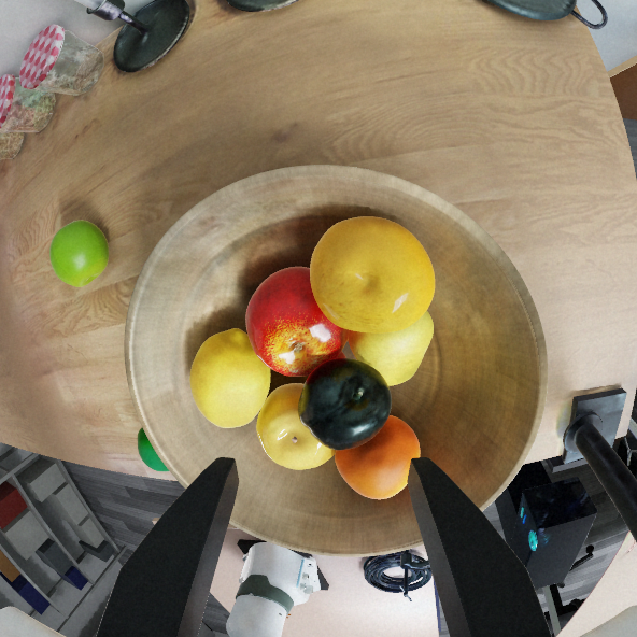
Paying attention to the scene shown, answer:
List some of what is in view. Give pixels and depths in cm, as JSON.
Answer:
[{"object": "bright green fruit", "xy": [73, 267], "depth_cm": 28.6}, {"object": "dark round fruit", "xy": [353, 399], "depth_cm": 21.1}, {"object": "glass jar", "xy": [80, 72], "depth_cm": 24.9}, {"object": "yellow lemon", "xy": [238, 396], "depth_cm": 24.0}, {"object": "golden-yellow fruit", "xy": [372, 278], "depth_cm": 17.6}]

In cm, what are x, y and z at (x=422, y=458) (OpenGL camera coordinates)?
(4.7, -6.4, -13.6)

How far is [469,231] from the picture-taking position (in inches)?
6.37

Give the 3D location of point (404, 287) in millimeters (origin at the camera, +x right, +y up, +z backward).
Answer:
(46, 16, -172)

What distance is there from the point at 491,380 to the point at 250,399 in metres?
0.184

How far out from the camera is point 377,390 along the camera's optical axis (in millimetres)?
215

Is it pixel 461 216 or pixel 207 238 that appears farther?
pixel 207 238

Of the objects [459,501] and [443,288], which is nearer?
[459,501]

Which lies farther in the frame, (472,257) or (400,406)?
(400,406)

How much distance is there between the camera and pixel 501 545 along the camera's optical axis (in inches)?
3.19

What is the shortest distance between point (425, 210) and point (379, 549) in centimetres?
27.2

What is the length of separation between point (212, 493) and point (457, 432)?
212 millimetres

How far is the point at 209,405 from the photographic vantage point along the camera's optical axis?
0.240 metres

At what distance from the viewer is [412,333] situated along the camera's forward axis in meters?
0.217

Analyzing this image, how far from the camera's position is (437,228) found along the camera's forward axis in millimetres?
179

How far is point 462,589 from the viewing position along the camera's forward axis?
6.8cm

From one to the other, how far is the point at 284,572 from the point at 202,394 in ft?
1.876

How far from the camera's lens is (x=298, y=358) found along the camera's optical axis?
231 mm
